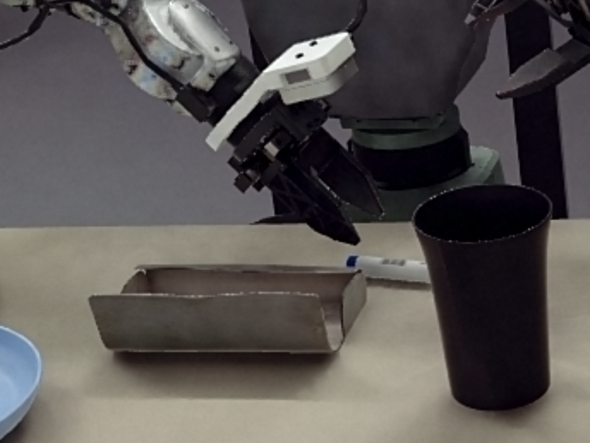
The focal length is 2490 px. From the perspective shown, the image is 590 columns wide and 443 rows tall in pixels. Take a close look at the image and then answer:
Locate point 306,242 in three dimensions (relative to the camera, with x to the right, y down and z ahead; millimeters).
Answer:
(8, 15, 1733)

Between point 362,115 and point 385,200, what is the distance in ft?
0.239

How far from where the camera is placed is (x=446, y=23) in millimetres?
1820

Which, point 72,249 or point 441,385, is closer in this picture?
point 441,385

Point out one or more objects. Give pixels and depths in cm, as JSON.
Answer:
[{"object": "grey glasses case", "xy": [240, 325], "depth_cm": 156.0}, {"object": "black cup", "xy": [481, 258], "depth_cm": 142.4}]

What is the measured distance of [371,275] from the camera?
1661 millimetres

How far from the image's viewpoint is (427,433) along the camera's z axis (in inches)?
57.60

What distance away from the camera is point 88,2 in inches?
65.05

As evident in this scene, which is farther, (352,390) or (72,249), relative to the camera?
(72,249)

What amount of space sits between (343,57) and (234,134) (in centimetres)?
9.3

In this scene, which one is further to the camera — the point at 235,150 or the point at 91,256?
the point at 91,256

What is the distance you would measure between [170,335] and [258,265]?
0.088m

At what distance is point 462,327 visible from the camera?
1.455 meters

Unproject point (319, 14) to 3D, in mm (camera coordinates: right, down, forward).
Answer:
(18, -153, 1838)

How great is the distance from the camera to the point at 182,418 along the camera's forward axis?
4.987 feet

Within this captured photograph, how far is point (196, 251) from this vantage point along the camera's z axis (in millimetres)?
1743

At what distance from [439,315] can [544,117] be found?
1.216 meters

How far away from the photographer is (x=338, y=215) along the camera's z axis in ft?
5.336
